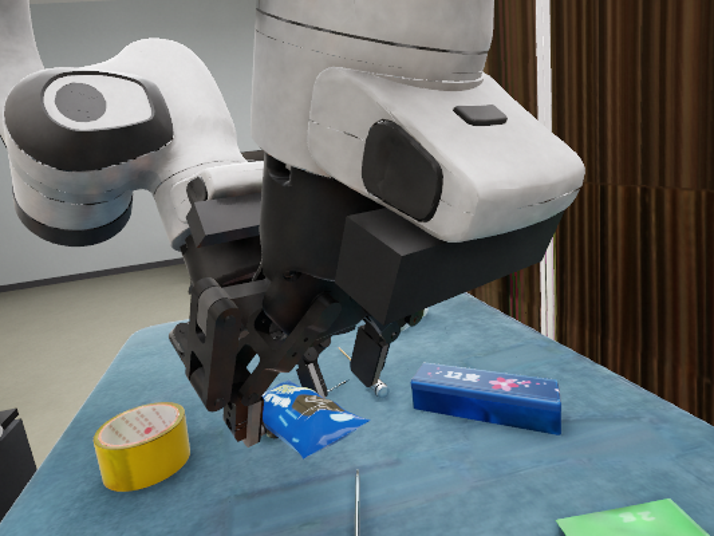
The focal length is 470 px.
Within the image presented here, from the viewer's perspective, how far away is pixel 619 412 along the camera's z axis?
0.52 metres

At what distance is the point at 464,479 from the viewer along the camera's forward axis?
0.44 metres

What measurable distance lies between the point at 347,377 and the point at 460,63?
1.841ft

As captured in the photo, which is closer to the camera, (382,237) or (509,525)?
(382,237)

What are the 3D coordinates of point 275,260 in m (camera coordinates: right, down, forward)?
(-0.036, -0.003, 0.202)

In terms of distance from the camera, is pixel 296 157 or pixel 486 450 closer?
pixel 296 157

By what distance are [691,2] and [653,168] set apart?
25.9cm

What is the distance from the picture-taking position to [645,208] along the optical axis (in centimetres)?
88.8

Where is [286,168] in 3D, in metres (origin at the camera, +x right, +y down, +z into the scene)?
(-0.029, -0.041, 0.189)

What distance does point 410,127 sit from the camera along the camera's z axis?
133 mm

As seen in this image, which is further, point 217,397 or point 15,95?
point 15,95

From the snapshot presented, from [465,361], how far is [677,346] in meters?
0.50

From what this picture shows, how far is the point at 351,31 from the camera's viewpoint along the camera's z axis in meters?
0.14

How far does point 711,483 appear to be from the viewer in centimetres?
40.3

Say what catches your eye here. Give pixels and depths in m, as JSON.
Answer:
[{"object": "blue cookie packet", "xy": [288, 422], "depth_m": 0.351}, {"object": "yellow tape roll", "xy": [158, 453], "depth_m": 0.473}, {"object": "dark blue box", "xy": [531, 421], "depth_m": 0.496}]

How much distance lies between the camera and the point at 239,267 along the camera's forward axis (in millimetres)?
369

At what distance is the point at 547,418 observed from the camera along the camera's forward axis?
1.598 feet

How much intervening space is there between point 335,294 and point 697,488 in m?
0.38
